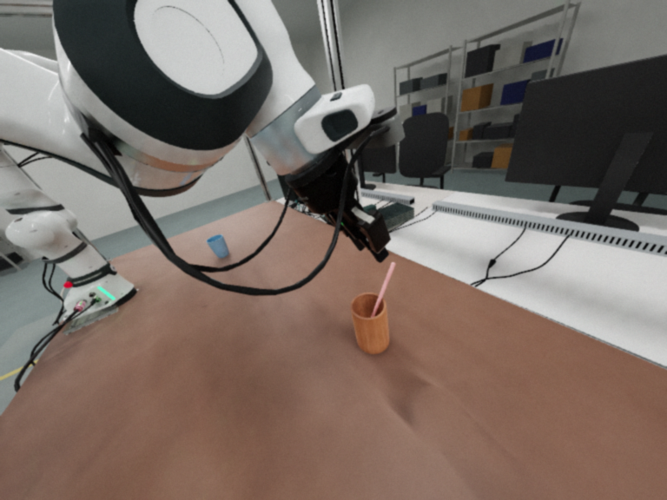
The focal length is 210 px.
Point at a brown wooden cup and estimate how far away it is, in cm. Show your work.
Pixel: (360, 305)
Opposite edges: (366, 292), (374, 354)
Apparent size = √((374 − 366)² + (354 − 292)²) = 63 px
Physical size ≈ 14.6 cm
Depth = focal length × physical size ÷ apparent size = 210 × 14.6 ÷ 63 = 48.7 cm
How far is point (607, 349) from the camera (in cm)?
42.3
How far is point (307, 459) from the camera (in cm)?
36.9
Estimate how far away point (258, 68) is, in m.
0.140
